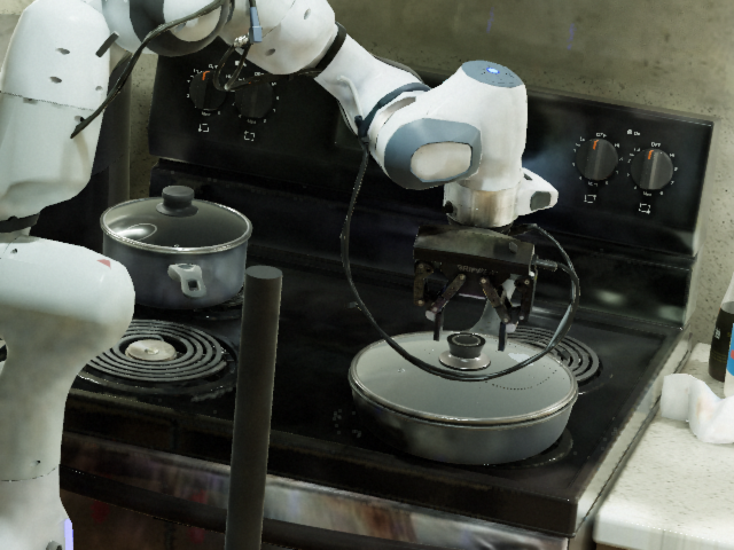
<question>Does the spot at <574, 42> or the grey frying pan at pixel <483, 441> sit farther from the camera?</question>
<answer>the spot at <574, 42></answer>
<question>Is distance camera to the white cloth at pixel <712, 411> smaller than 9 meters? Return a boolean.</question>
<answer>true</answer>
<question>Tell me the distance from the viewpoint to the dark pot at pixel <208, 287>.</question>
<answer>around 3.71 meters</answer>
<question>Measure how far the grey frying pan at pixel <483, 441> and the glass lid at pixel <169, 212> are from each other.</question>
<answer>around 0.62 meters</answer>
<question>Check whether the distance from the camera to the glass lid at pixel <169, 212> is below 2 meters. Return a boolean.</question>
<answer>false</answer>
